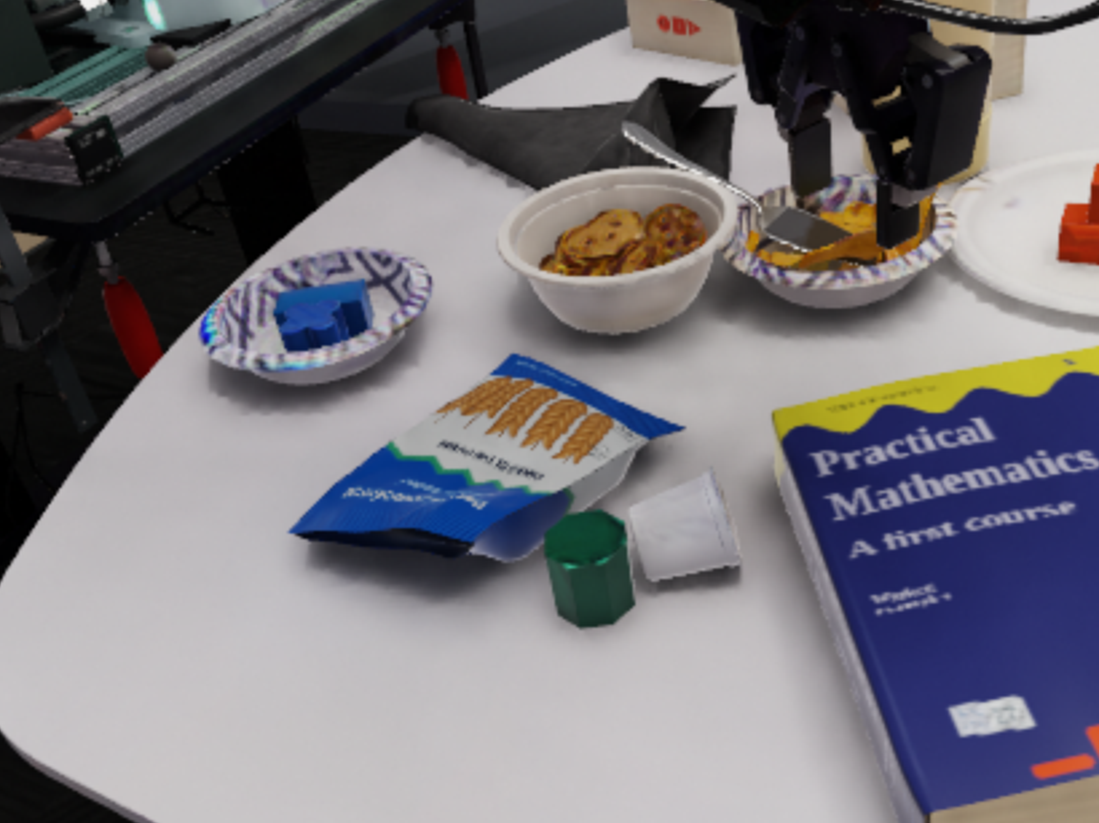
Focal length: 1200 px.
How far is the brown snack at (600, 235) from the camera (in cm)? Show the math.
Real size ≈ 5.8 cm
Edge pixels: (565, 250), (643, 219)
Size in the image = √((643 − 565)² + (250 − 219)²) = 84 px
Distance = focal length × real size ÷ size in the image = 1200 × 5.8 ÷ 84 = 82.9 cm
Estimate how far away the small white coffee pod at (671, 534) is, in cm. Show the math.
Real size ≈ 4.7 cm
Edge pixels: (635, 547), (731, 515)
Size in the image = √((731 − 635)² + (547 − 515)²) = 101 px
Distance = focal length × real size ÷ size in the image = 1200 × 4.7 ÷ 101 = 55.8 cm
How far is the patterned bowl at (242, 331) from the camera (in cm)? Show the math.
Real size ≈ 14.9 cm
Edge pixels: (201, 347), (431, 289)
Size in the image = √((431 − 201)² + (347 − 289)²) = 237 px
Distance = focal length × real size ÷ size in the image = 1200 × 14.9 ÷ 237 = 75.4 cm
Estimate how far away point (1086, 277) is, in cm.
74.6
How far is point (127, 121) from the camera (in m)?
0.878
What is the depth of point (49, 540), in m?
0.674
